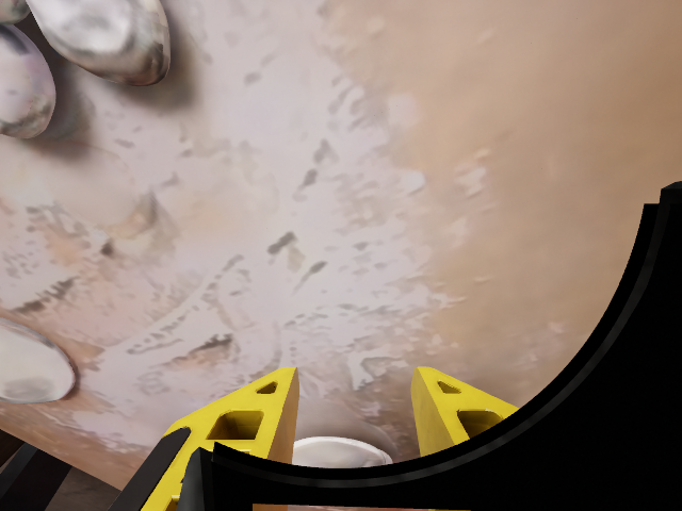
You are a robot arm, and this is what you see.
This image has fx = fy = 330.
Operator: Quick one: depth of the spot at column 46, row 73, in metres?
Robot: 0.090 m
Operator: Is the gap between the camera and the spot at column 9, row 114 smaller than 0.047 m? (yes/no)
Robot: no
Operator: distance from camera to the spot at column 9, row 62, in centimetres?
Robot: 8.4 cm
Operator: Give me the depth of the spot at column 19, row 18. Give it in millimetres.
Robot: 83 mm
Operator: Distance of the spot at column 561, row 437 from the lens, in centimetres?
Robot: 1.4 cm
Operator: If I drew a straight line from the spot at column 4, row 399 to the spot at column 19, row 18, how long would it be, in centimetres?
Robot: 20.0 cm
